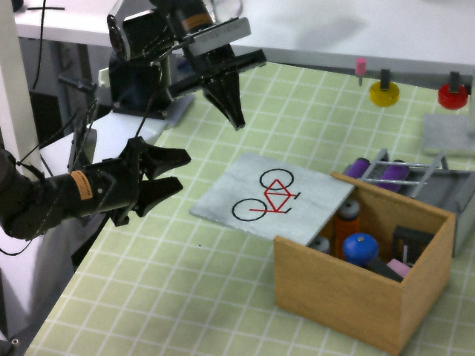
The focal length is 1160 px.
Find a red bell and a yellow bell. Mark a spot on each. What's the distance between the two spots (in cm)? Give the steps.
Red bell: pixel (456, 99), depth ≈ 176.0 cm
Yellow bell: pixel (378, 90), depth ≈ 178.2 cm
Offset in the image plane ≈ 11.8 cm
Depth offset = 178.2 - 176.0 = 2.2 cm
Straight-line distance = √(offset in the image plane² + depth offset²) = √(11.8² + 2.2²) = 12.0 cm
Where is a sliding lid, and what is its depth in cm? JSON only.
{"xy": [280, 192], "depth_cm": 156.6}
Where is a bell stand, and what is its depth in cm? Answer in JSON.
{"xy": [443, 128], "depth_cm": 183.1}
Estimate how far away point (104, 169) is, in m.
1.465
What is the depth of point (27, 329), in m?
1.803
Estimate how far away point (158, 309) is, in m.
1.562
